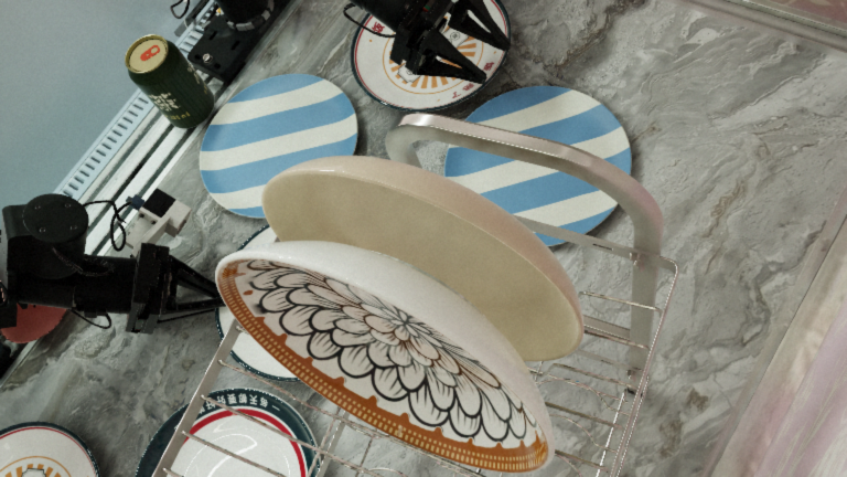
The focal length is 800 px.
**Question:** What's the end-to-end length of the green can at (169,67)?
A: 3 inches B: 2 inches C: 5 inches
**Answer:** C

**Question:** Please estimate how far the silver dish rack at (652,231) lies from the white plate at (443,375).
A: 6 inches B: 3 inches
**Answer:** A

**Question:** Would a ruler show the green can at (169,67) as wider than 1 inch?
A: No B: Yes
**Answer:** B

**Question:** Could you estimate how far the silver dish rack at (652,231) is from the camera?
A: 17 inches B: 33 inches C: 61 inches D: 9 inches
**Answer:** A

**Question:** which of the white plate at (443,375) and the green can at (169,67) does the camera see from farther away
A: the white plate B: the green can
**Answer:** B

